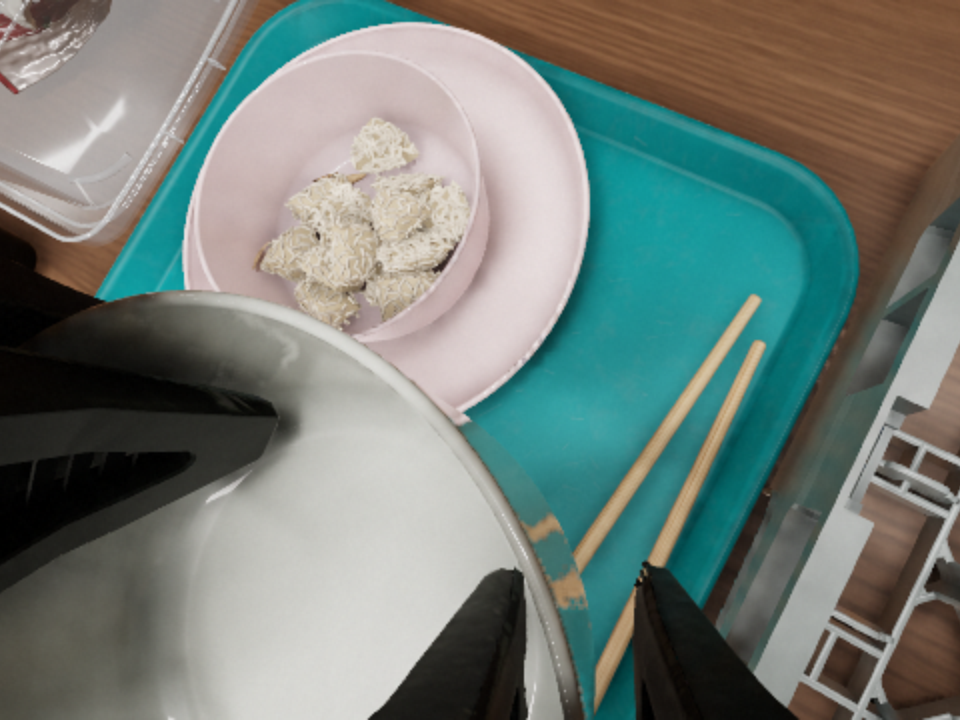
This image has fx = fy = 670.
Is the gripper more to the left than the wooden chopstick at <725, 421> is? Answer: yes
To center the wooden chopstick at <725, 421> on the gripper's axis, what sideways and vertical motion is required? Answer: right by 0.055 m and down by 0.052 m
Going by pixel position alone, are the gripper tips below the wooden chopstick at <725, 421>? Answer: yes
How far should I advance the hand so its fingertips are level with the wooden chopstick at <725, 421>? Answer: about 0.157 m
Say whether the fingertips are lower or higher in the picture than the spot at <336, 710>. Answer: higher
